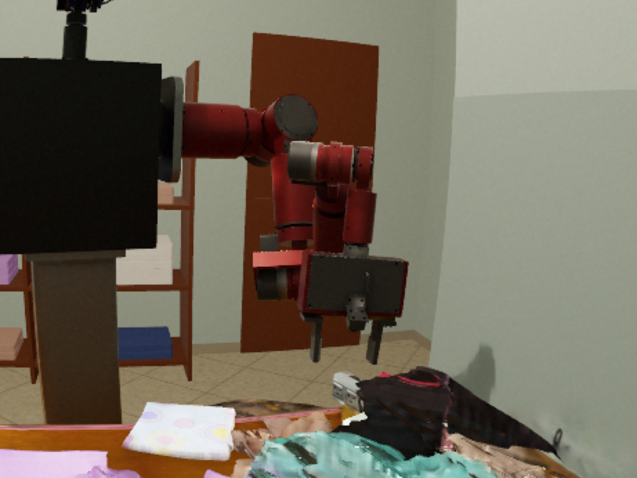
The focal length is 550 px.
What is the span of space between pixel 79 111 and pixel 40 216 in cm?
18.1

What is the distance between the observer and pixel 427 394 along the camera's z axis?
67.2cm

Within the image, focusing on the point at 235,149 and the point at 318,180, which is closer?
the point at 318,180

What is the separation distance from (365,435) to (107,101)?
64.1 centimetres

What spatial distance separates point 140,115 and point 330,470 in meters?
0.64

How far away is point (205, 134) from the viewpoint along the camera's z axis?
96.6 centimetres

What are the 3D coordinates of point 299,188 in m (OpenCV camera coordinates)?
(-0.034, -0.089, 0.971)

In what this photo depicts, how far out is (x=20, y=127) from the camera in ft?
2.50

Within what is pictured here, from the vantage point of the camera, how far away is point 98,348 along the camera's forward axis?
91.3 centimetres

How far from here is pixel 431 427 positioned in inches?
25.33

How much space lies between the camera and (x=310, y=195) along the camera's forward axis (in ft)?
3.21

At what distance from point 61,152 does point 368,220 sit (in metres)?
0.49

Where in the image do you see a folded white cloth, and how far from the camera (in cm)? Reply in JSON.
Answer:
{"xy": [177, 434], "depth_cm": 76.0}

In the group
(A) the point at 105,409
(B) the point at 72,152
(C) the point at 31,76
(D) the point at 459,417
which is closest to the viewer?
(D) the point at 459,417

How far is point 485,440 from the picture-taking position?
65.8cm

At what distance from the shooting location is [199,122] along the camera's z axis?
0.96 m

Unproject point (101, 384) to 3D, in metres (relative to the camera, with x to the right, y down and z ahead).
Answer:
(-0.390, 0.269, 0.927)

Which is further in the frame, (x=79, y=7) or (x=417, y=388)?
(x=79, y=7)
